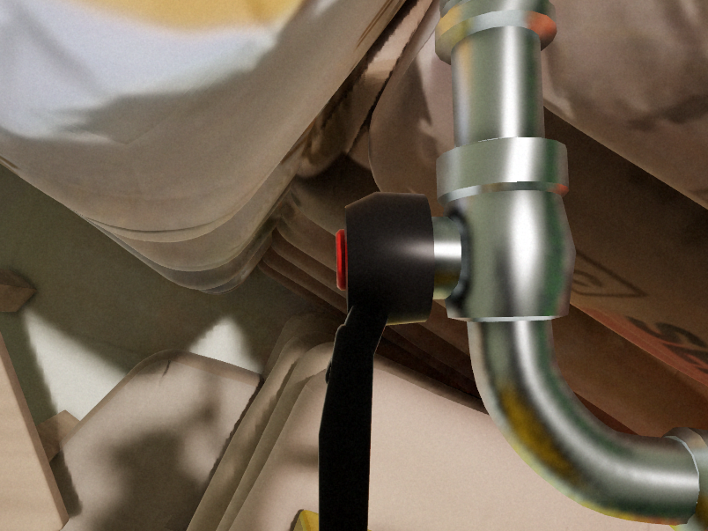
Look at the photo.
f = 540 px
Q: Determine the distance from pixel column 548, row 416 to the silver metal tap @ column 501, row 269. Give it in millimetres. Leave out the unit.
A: 21
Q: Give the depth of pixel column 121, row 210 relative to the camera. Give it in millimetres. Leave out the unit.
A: 142
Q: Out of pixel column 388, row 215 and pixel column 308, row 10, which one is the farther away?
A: pixel column 308, row 10
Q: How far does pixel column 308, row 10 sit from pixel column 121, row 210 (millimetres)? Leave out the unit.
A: 70
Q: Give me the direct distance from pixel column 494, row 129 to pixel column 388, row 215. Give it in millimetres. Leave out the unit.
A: 20
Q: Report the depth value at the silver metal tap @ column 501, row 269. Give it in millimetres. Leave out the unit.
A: 73
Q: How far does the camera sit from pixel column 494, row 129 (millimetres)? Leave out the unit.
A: 77
